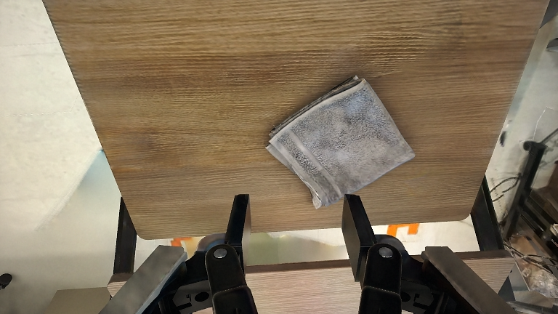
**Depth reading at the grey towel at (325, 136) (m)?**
0.492 m

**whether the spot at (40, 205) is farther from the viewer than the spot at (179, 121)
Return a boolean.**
true

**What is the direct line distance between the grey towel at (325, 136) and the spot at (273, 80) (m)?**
0.112 m

